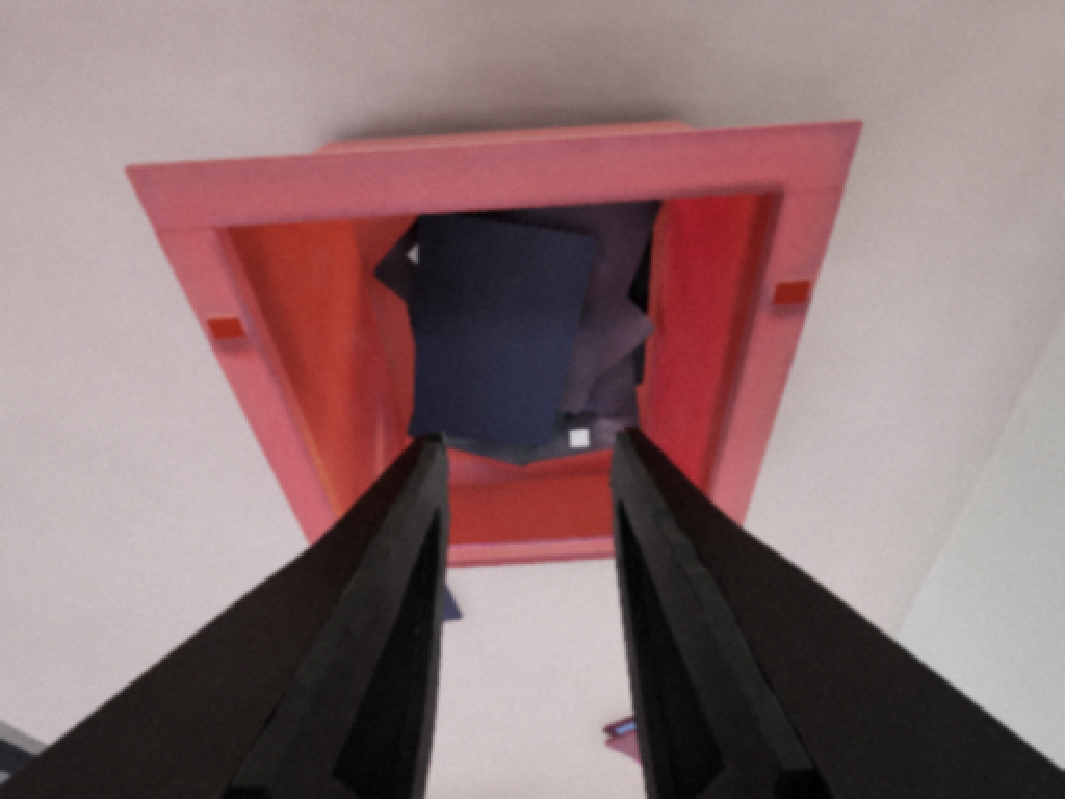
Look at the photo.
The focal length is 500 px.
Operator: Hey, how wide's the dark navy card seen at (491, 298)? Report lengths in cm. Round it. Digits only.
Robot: 5
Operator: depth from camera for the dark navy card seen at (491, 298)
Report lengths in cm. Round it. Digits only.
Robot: 16
